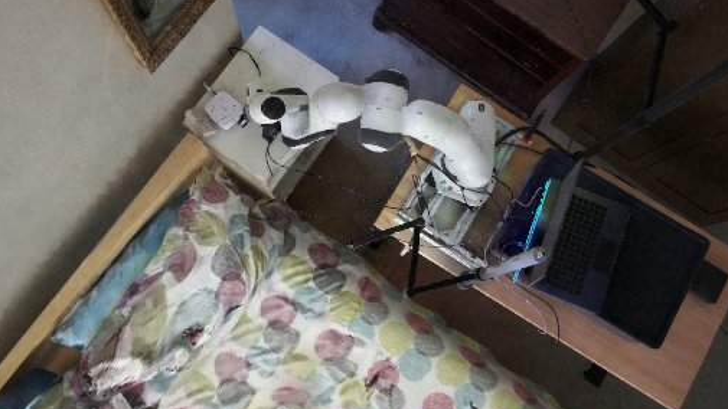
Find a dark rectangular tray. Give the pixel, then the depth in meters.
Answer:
(643,277), 1.950 meters

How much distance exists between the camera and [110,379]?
2.05m

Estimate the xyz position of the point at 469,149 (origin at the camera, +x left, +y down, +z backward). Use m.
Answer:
(-0.289, -0.153, -1.715)

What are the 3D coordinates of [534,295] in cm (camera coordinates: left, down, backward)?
(-57.9, 31.2, -211.9)

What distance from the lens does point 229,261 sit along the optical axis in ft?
7.13

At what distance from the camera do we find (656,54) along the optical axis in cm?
180.1

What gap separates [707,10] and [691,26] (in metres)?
0.09

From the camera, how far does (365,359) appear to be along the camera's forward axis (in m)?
2.31

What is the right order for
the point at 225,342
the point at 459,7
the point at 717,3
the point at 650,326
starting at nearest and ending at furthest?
the point at 717,3 < the point at 650,326 < the point at 225,342 < the point at 459,7

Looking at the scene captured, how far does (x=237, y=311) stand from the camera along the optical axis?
7.612 ft

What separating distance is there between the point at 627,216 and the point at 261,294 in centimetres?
130.9

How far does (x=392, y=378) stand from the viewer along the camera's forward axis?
230.6 centimetres

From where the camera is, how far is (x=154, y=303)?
2055 mm

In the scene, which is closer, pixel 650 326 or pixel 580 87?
pixel 650 326

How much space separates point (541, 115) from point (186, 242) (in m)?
1.29

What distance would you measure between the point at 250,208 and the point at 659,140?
167.8 centimetres

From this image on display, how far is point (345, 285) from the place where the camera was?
94.44 inches

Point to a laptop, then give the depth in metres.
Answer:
(564, 212), 1.697 metres

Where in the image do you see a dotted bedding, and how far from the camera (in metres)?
[203, 245], 2.119 metres

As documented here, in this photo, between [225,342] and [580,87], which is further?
[580,87]
